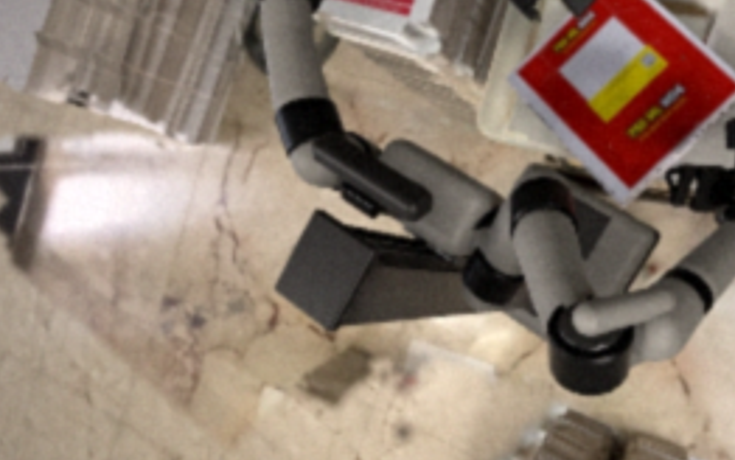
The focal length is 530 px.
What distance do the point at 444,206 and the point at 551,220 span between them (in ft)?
0.658

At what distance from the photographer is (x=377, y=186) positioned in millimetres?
674

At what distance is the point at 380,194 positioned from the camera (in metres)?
0.674

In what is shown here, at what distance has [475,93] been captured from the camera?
1.467 m

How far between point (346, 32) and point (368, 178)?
807 millimetres

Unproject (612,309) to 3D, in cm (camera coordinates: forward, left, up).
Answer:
(45.8, -23.5, -7.6)

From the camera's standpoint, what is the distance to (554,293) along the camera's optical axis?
20.81 inches

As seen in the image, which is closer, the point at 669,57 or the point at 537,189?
the point at 537,189

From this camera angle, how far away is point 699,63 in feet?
2.842

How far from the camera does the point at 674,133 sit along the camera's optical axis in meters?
0.871

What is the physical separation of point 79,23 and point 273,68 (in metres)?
1.503

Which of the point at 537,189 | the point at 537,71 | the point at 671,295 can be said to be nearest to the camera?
the point at 671,295

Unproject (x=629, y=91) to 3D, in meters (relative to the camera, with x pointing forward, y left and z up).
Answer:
(0.925, -0.495, 0.263)

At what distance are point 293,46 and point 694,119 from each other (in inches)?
26.57

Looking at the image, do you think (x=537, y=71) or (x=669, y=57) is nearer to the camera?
(x=669, y=57)

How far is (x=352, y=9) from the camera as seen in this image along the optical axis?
50.84 inches

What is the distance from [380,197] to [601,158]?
0.500 metres

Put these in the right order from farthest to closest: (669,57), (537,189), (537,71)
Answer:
(537,71)
(669,57)
(537,189)

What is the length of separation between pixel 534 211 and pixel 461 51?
0.797 meters

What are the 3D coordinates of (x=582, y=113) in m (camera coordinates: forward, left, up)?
(0.966, -0.417, 0.224)

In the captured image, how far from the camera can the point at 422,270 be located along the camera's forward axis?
2.727ft

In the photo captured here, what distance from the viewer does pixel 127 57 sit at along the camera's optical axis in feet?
7.267
